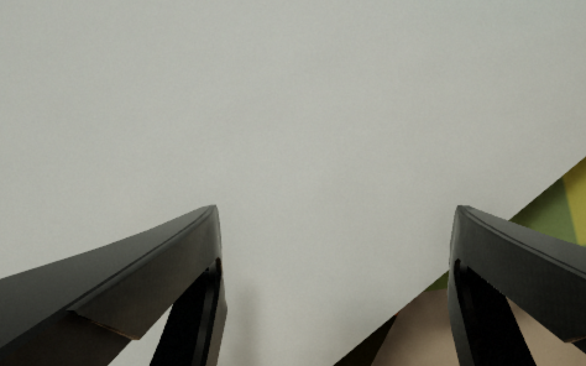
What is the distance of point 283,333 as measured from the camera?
0.15 meters

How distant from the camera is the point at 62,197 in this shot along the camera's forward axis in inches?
6.16

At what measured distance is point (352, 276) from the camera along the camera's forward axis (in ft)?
0.48

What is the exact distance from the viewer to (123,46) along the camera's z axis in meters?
0.16

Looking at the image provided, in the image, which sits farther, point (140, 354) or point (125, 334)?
point (140, 354)

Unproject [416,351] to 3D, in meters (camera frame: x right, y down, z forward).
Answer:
(0.056, 0.077, 0.230)

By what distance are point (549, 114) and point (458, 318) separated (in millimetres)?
88

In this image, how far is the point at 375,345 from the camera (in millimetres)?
202

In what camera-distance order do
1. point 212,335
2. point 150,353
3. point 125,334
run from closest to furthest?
point 125,334, point 212,335, point 150,353

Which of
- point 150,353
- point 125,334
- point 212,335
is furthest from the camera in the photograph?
point 150,353

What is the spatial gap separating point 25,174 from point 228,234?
0.216 ft

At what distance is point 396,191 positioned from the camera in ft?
0.49

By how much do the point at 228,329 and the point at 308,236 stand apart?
3.5cm

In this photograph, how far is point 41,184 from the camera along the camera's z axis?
157mm

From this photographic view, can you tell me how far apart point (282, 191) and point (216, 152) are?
2.4cm

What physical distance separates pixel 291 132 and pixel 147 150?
4.5 cm

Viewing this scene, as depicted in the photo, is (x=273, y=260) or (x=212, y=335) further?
(x=273, y=260)

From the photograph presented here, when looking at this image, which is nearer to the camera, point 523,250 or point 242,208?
point 523,250

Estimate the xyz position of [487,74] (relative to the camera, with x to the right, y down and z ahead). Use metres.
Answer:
(0.061, -0.034, 0.155)

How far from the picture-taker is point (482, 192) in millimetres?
149

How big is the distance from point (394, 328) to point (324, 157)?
0.376ft

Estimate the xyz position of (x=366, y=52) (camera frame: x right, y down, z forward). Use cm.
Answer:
(2.4, -4.2, 15.9)

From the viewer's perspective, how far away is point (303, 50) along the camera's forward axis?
160 millimetres
